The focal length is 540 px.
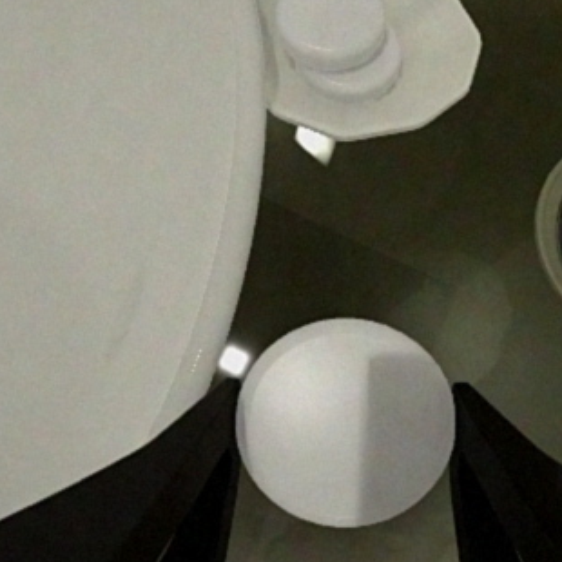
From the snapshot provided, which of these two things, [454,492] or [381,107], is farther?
[381,107]

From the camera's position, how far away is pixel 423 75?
199 mm

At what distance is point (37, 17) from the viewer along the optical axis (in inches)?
11.40

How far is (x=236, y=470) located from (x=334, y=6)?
0.163 metres

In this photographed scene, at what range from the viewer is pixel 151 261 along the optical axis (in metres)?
0.227

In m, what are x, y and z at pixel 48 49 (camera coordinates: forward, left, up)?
(0.294, 0.148, 0.132)

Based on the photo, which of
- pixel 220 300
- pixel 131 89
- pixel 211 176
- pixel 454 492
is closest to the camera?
pixel 454 492

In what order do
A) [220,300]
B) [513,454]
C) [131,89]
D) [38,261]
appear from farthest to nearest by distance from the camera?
[38,261] → [131,89] → [220,300] → [513,454]

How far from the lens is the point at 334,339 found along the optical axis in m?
0.108

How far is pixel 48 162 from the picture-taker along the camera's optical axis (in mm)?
303

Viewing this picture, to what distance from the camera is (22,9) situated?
0.954 feet

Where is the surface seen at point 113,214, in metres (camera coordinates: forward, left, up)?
(0.265, 0.084, 0.030)

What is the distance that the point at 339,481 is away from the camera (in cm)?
10.3

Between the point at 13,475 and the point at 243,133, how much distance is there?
0.181 m

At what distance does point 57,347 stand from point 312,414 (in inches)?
7.62

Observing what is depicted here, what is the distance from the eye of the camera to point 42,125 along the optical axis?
1.000 feet

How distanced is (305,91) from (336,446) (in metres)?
0.147

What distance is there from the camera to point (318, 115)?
0.198 metres

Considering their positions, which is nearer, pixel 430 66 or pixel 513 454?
pixel 513 454

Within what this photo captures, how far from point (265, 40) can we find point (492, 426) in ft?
0.570

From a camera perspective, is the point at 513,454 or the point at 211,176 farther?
the point at 211,176

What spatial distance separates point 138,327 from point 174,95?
102 millimetres

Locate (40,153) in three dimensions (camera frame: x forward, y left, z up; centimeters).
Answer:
(30.6, 14.8, 6.9)
